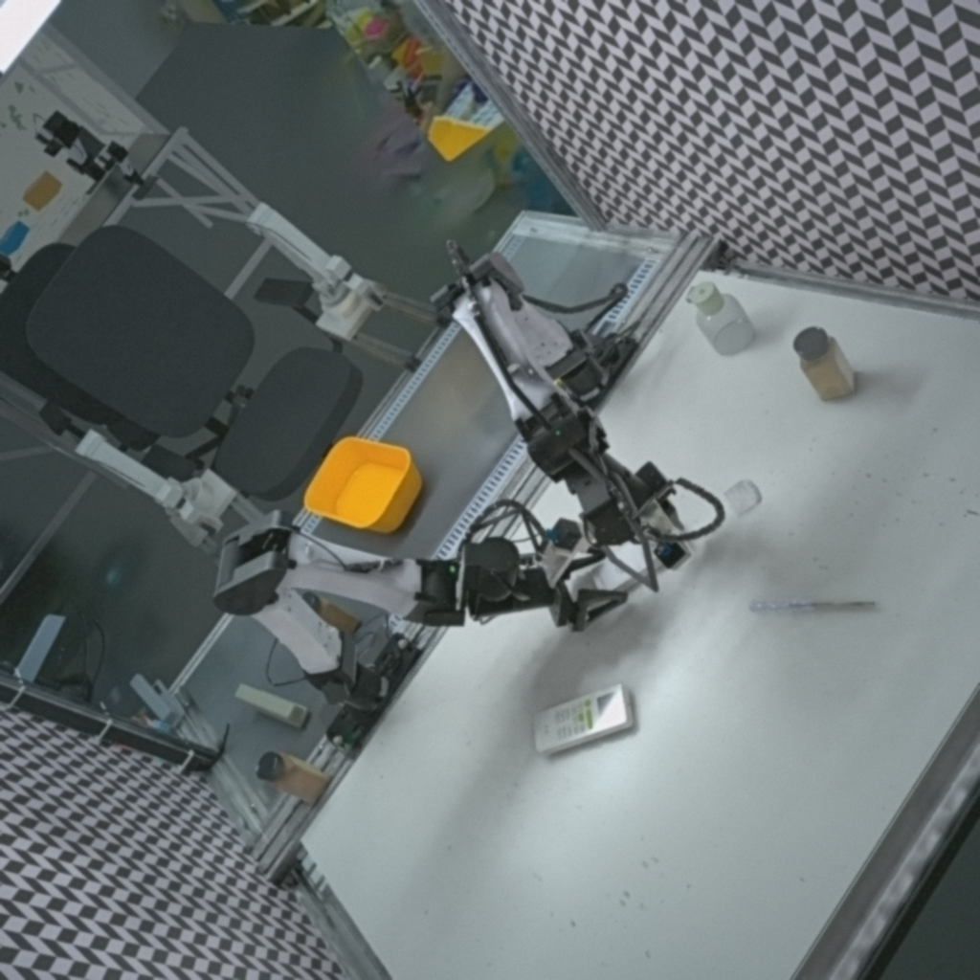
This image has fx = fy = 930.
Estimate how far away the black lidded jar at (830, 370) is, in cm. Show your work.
Actual size ≈ 5.8 cm
Edges: (810, 383), (847, 361)
Size in the image = √((847 − 810)² + (383 − 361)²) = 43 px
Distance from the camera = focal length × actual size ÷ size in the image = 930 × 5.8 ÷ 43 = 125.4 cm
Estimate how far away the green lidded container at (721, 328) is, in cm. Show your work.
Actual size ≈ 6.8 cm
Edges: (706, 339), (746, 312)
Size in the image = √((746 − 706)² + (339 − 312)²) = 48 px
Distance from the camera = focal length × actual size ÷ size in the image = 930 × 6.8 ÷ 48 = 131.8 cm
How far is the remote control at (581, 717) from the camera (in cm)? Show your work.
Actual size ≈ 5.7 cm
Edges: (575, 699), (589, 740)
Size in the image = √((589 − 575)² + (740 − 699)²) = 43 px
Distance from the camera = focal length × actual size ÷ size in the image = 930 × 5.7 ÷ 43 = 123.3 cm
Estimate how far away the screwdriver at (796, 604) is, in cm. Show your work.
Actual size ≈ 14.6 cm
Edges: (748, 606), (874, 602)
Size in the image = √((874 − 748)² + (606 − 602)²) = 126 px
Distance from the camera = focal length × actual size ÷ size in the image = 930 × 14.6 ÷ 126 = 107.8 cm
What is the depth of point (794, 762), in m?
1.022
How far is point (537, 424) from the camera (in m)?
1.082
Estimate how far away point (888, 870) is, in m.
0.931
